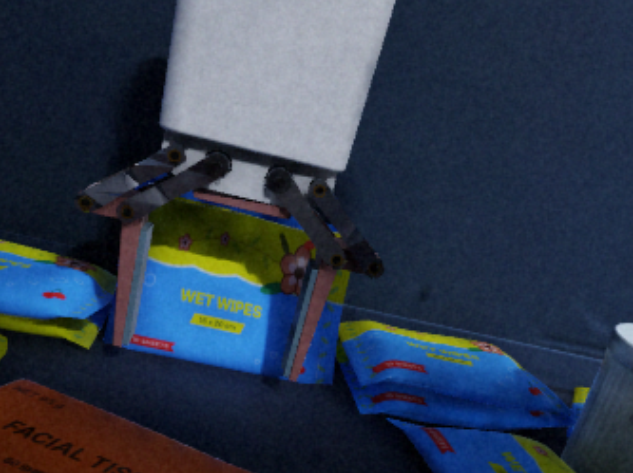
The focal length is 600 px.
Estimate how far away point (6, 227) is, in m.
0.377
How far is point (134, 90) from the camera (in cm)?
35.2
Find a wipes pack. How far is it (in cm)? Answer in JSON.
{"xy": [506, 386], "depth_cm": 34.7}
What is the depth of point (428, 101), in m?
0.362
